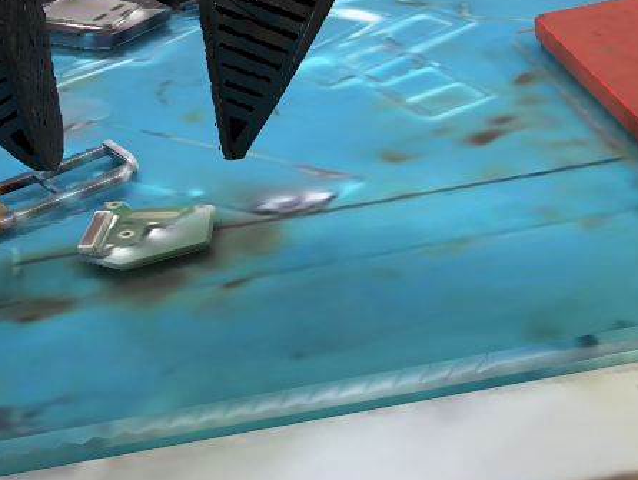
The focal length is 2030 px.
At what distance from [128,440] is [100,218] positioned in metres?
0.063

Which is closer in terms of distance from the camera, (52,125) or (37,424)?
(37,424)

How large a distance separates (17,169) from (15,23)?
0.057 meters

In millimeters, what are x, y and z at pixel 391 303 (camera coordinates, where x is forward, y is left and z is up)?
(310, -11, -10)

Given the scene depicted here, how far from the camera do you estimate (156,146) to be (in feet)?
1.212

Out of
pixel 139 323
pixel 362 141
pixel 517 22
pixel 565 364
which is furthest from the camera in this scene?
pixel 517 22

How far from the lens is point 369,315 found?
1.007 ft

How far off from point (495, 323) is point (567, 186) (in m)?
0.045

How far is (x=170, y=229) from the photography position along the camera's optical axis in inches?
13.11

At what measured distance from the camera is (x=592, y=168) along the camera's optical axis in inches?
13.48

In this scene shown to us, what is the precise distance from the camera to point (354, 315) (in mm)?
307

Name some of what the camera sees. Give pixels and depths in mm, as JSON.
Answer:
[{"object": "phone module", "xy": [135, 15], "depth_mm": 417}, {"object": "small green circuit board", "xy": [105, 237], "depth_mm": 333}]

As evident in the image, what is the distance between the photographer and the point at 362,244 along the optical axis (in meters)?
0.327

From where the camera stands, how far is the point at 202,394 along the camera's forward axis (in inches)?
11.50

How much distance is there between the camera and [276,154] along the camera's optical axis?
36.1cm

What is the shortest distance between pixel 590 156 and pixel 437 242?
37 mm

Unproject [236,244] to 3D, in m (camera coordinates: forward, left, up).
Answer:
(0.332, 0.013, -0.001)
